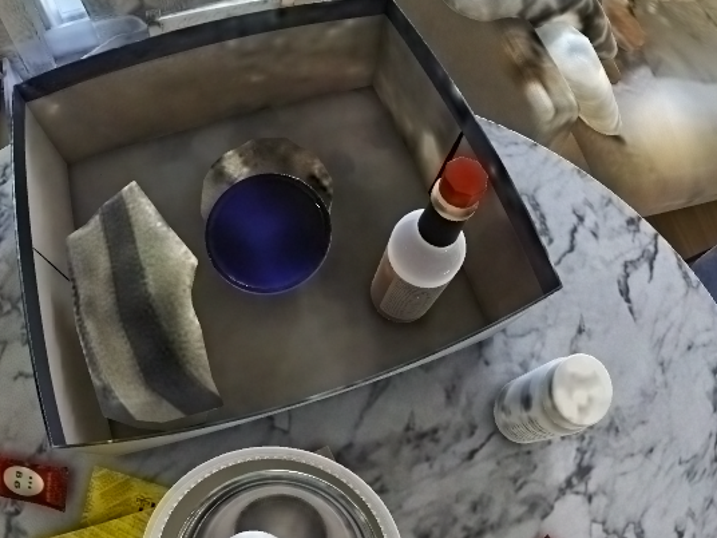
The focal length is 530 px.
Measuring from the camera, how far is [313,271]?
1.121 feet

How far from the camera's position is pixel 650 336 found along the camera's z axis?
42.9 cm

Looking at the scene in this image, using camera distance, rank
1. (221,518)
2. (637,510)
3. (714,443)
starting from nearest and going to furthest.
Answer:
(221,518) → (637,510) → (714,443)

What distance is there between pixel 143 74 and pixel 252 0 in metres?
0.573

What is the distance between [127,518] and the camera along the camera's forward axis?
31.9cm

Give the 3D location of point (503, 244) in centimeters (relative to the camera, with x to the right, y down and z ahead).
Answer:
(10.2, -1.7, 35.9)

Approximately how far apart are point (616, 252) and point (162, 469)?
42.8cm

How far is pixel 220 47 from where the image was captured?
37.9 cm

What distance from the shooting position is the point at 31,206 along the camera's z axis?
0.308 m

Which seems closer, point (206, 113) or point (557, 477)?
point (557, 477)

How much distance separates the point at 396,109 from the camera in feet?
1.502

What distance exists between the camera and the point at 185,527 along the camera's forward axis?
0.693 feet

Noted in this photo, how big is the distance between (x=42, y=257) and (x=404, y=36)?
1.042 feet

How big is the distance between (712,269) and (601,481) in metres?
0.625

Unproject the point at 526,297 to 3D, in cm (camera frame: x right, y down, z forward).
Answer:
(11.5, 2.0, 34.8)

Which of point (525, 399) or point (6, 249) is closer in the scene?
point (525, 399)

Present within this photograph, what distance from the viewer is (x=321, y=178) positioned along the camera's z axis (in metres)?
0.368

